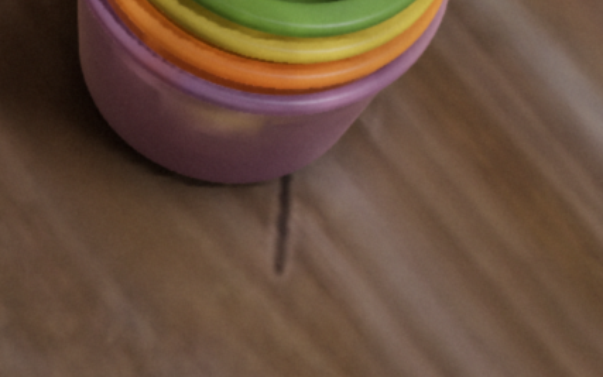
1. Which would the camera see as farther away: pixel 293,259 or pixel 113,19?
It would be pixel 293,259.
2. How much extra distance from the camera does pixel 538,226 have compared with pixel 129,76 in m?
Depth difference is 0.039 m.
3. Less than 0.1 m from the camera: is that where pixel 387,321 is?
nope
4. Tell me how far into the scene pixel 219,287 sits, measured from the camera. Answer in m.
Depth: 0.253 m.
